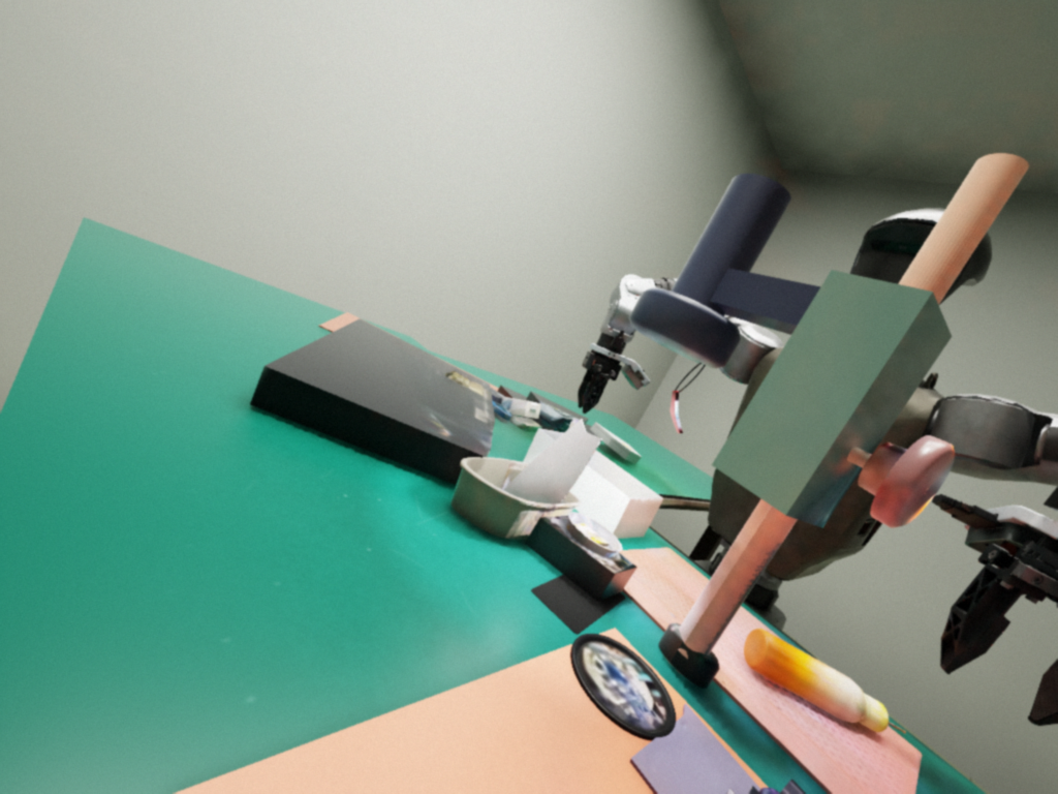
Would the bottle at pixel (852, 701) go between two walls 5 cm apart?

Yep

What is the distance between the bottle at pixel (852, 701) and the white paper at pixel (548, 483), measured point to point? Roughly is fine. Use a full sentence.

The 3D distance between the bottle at pixel (852, 701) and the white paper at pixel (548, 483) comes to 31 cm.

